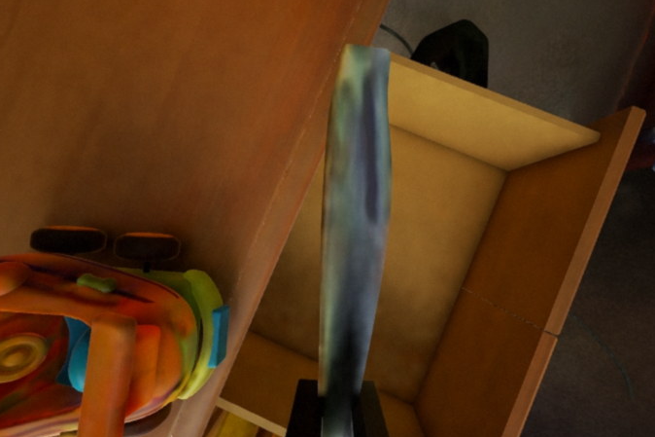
<question>How much higher or lower than the tool line is the orange toy car at x=22, y=313, as seen by the wrist camera in cm? Return JSON. Use signs: + is up.</question>
<answer>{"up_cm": 1.6}</answer>
<question>left or right to line up w/ the orange toy car at x=22, y=313? Return JSON.</question>
<answer>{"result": "left"}</answer>
<question>What is the forward (approach-axis) distance from the jaw tips to the orange toy car at x=22, y=313 in cm? Return JSON.</question>
<answer>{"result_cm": 3.3}</answer>
